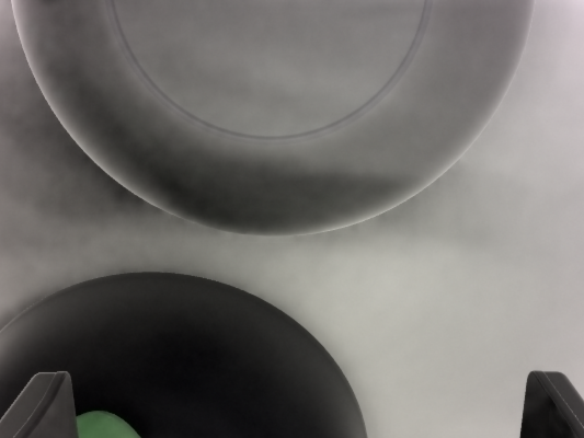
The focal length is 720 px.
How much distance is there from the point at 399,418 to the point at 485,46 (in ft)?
0.533

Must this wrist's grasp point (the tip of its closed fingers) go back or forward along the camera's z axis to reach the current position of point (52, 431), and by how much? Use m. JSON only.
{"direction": "back", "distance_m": 0.027}

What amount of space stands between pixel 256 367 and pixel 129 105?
3.99 inches

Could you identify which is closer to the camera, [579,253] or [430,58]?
[430,58]

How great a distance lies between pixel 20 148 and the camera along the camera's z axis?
0.262 meters

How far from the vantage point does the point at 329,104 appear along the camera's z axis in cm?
18.9

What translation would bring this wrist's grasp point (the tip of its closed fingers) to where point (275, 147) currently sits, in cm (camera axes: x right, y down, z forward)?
(-0.7, -5.2, 4.2)

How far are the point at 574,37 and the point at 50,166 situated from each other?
0.631 feet

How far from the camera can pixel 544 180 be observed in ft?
0.864

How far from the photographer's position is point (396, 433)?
11.54 inches

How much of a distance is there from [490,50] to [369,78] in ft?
0.113

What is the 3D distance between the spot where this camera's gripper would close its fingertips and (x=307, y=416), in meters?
0.102

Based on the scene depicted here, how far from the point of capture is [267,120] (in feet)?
0.625

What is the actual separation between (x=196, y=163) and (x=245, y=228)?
32 mm

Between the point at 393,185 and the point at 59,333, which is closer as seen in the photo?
the point at 393,185

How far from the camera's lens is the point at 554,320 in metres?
0.279

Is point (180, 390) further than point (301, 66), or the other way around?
point (180, 390)

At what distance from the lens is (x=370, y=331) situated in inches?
11.05

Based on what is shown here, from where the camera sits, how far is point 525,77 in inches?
9.96

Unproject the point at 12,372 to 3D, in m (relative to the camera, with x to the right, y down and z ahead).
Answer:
(-0.093, 0.051, 0.241)

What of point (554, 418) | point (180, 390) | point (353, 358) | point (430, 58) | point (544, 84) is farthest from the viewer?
point (353, 358)

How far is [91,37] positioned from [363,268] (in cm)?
13.5

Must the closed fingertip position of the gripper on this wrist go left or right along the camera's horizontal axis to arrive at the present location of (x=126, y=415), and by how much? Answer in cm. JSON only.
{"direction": "left", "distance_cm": 5.3}

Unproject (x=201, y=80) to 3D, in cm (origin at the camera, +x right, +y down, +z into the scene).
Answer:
(-2.4, -3.6, 18.8)

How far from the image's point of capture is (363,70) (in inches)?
7.35

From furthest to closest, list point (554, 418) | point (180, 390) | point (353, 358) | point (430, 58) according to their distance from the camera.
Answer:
point (353, 358), point (180, 390), point (430, 58), point (554, 418)

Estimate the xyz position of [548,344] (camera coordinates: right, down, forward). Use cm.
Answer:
(10.1, 4.9, 28.1)
